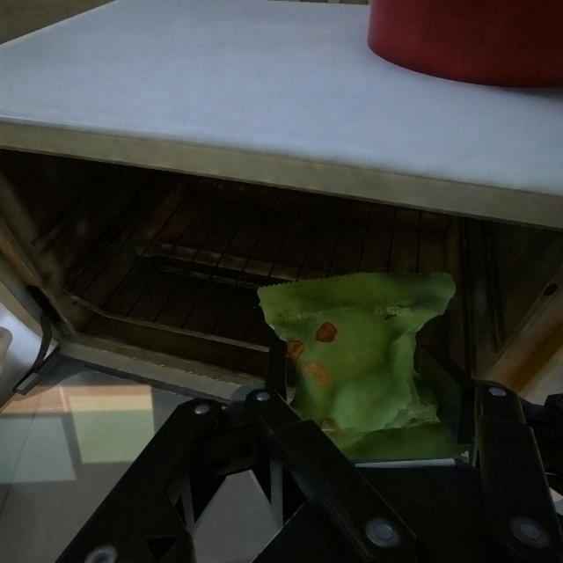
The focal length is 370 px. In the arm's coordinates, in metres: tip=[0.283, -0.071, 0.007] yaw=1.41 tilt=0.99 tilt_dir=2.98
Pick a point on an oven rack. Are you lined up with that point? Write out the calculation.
Oven rack: at (115, 230)
Where the gripper would land, going straight down: (335, 431)
Offset right in the picture ≈ -0.162 m
Offset up in the picture ≈ 0.144 m
Picture right, in the arm's axes = (cos(yaw), sin(yaw)) = (cos(1.41), sin(1.41)) = (0.160, 0.987)
Picture up, in the arm's axes = (-sin(yaw), cos(yaw)) = (-0.987, 0.160)
Move = offset right × picture right + offset up × picture up = -0.162 × (0.160, 0.987) + 0.144 × (-0.987, 0.160) = (-0.168, -0.137) m
Target = tip + move = (0.283, -0.071) + (-0.168, -0.137) = (0.115, -0.208) m
Length of the move = √((-0.168)² + (-0.137)²) = 0.217 m
Lined up (within 0.02 m)? 0.217 ≥ 0.02, so no
